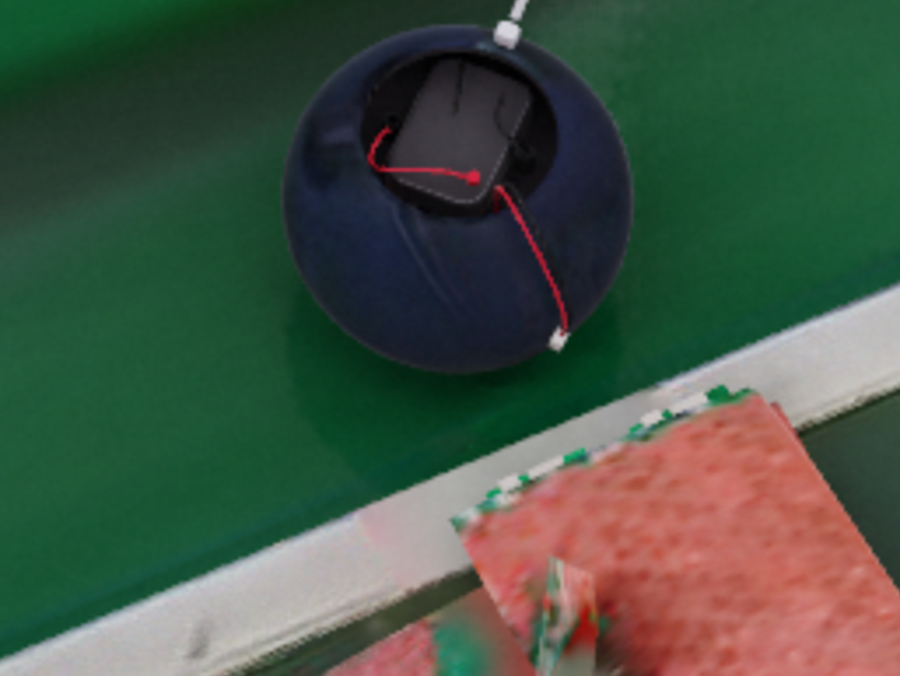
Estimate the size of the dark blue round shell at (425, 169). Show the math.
Real size: about 13.2 cm
Opposite edges: (327, 80), (588, 317)
Size in pixels = sqrt((588 - 327)^2 + (317 - 80)^2) = 353 px
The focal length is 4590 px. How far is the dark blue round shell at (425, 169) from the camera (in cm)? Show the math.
Depth = focal length * real size / size in pixels = 4590 * 13.2 / 353 = 171.6 cm
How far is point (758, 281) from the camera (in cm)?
183.0
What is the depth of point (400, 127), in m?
1.736
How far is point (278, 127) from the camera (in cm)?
183.2
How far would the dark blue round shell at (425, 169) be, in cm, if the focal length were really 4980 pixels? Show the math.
Depth = focal length * real size / size in pixels = 4980 * 13.2 / 353 = 186.2 cm
